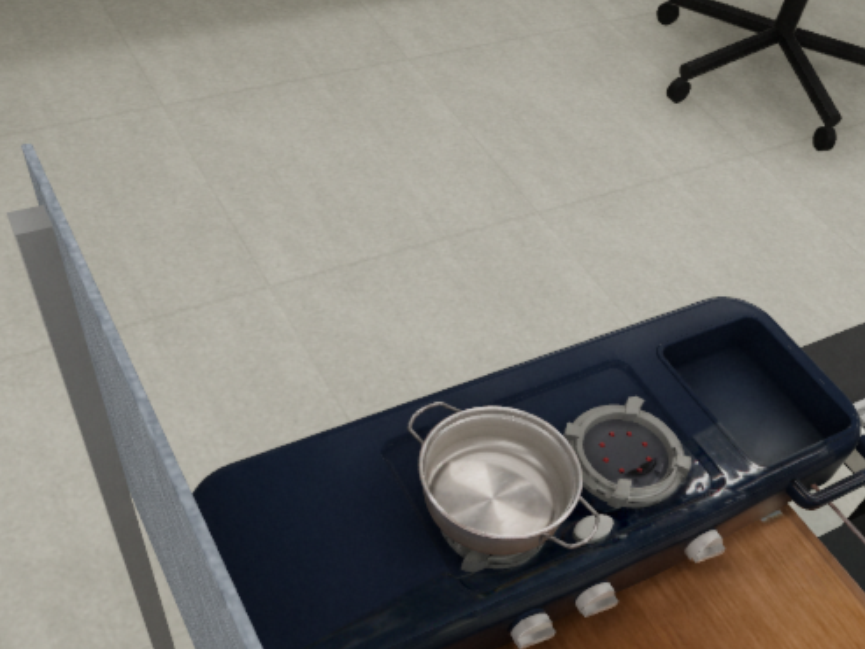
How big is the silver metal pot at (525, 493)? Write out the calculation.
Physical size: about 10.0 cm
Edges: (421, 482), (580, 468)
Size in the image = sqrt((580 - 421)^2 + (482 - 468)^2) = 160 px
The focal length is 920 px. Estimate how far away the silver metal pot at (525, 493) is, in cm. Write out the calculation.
Distance = focal length * physical size / size in the image = 920 * 10.0 / 160 = 57.5 cm
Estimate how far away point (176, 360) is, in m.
1.59
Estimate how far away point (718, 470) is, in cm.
63.3
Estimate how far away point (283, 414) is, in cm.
155.1
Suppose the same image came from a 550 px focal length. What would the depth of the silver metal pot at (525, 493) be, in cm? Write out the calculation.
Distance = focal length * physical size / size in the image = 550 * 10.0 / 160 = 34.4 cm
